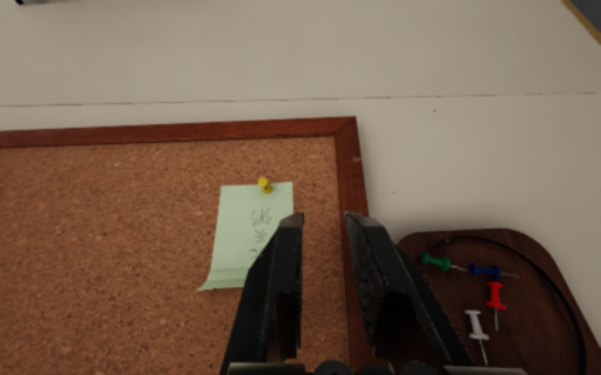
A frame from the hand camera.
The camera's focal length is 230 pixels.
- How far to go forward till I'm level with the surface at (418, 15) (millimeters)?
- 243 mm ahead.
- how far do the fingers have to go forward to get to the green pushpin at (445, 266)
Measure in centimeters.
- 0.6 cm along the approach axis.
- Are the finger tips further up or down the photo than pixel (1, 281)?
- In the photo, the finger tips appear further up.
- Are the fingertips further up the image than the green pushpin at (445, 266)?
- Yes.
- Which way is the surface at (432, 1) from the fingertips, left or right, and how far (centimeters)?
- Roughly 14.4 cm to the right.
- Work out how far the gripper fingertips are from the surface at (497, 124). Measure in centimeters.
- approx 18.7 cm
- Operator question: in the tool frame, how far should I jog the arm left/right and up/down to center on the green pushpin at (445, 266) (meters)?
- Move 0.070 m to the right and 0.036 m down.
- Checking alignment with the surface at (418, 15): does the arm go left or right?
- Going by the photo, right.
